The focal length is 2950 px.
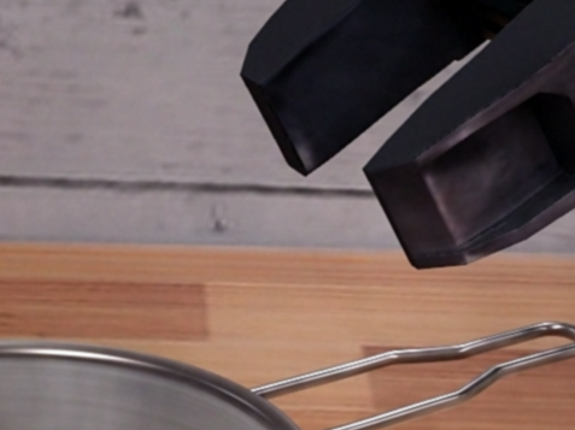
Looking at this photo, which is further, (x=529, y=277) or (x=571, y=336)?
(x=529, y=277)

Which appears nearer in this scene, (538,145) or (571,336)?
(538,145)

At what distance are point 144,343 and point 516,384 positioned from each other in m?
0.07

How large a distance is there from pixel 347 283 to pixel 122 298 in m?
0.05

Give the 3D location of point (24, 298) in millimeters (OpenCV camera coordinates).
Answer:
(-54, 17, 600)

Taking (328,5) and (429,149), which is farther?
(328,5)

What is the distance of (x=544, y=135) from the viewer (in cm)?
46.4

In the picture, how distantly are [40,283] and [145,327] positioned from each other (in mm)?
30

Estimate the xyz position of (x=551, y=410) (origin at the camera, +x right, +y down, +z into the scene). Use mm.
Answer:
(51, 37, 564)

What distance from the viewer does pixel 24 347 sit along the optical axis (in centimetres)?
51.3

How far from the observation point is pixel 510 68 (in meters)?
0.46

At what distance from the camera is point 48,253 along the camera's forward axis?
0.62 meters

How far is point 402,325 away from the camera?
0.60 m

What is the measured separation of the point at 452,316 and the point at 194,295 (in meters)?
0.05

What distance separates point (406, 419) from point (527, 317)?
11.1 cm

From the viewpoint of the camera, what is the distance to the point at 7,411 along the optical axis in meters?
0.52

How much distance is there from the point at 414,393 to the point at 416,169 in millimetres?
123

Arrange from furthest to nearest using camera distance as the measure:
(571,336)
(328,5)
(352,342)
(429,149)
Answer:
1. (352,342)
2. (571,336)
3. (328,5)
4. (429,149)

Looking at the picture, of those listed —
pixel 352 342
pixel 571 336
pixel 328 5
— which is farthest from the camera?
pixel 352 342

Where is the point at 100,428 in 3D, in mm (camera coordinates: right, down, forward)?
(-33, 37, 515)

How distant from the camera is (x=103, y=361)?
0.51m

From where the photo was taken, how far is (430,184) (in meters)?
0.46

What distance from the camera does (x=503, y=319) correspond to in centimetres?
60.2
